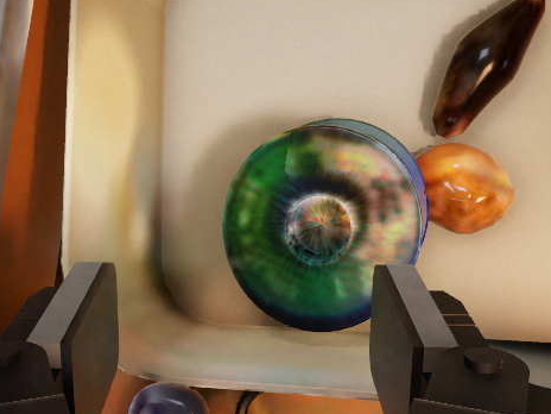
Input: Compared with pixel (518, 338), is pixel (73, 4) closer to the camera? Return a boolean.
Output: True
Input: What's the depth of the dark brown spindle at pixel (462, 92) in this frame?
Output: The depth at the dark brown spindle at pixel (462, 92) is 222 mm.
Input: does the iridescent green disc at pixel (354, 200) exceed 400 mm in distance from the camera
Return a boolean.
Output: False
